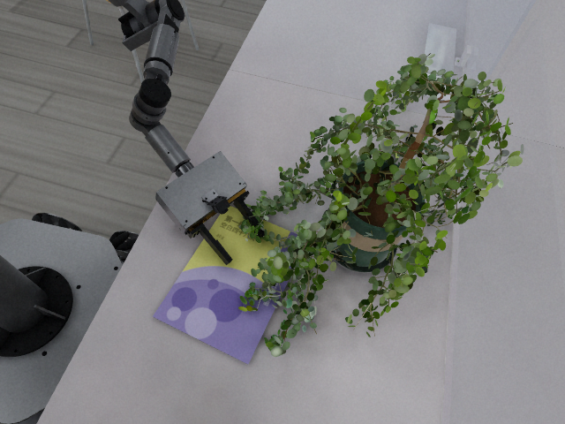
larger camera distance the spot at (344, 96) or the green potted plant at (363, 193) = The spot at (344, 96).
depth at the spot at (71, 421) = 59.6 centimeters.
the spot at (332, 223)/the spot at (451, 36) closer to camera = The spot at (332, 223).
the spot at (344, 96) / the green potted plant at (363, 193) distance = 48.0 centimeters.
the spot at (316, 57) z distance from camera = 107.2 centimeters.
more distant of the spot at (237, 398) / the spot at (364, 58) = The spot at (364, 58).
